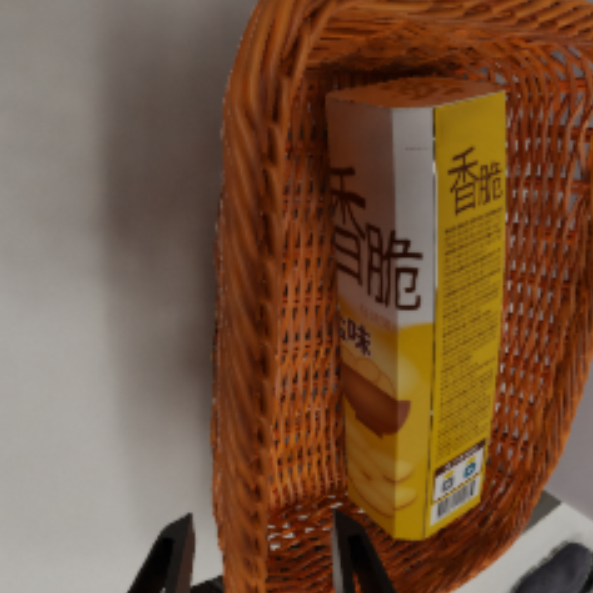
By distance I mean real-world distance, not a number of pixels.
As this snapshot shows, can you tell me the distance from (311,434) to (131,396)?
0.306 ft

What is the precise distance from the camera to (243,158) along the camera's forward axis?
5.36 inches

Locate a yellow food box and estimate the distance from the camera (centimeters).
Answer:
[404, 476], 26.6 centimeters

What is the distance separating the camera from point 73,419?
0.243 m

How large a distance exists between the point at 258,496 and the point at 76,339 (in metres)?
0.095

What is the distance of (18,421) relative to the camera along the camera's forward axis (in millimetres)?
230

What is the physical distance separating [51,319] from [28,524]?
0.354ft

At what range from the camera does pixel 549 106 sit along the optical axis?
25.1 cm

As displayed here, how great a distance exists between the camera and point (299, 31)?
0.129m

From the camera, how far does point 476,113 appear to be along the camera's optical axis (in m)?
0.199

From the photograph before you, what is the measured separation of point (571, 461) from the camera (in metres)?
0.380

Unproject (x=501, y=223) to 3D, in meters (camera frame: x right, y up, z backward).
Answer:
(0.080, 0.026, -0.227)

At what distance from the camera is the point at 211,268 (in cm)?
24.9

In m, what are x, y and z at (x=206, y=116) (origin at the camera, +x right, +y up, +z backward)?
(-0.034, 0.067, -0.220)

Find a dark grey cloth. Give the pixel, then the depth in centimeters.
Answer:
[556, 589], 60.3 centimeters

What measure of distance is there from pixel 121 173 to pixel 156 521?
178 millimetres
